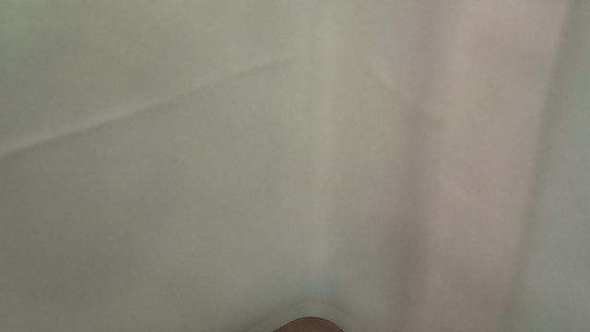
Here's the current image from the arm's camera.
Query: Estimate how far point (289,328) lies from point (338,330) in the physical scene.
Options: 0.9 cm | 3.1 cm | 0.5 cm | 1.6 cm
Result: 3.1 cm
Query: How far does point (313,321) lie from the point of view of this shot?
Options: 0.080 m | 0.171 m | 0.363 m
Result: 0.363 m
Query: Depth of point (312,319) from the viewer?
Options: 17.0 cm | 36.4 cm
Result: 36.4 cm
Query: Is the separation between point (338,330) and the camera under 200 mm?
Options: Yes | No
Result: No
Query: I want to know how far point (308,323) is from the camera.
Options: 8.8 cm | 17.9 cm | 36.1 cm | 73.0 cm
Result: 36.1 cm
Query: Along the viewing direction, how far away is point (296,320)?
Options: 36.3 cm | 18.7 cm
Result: 36.3 cm
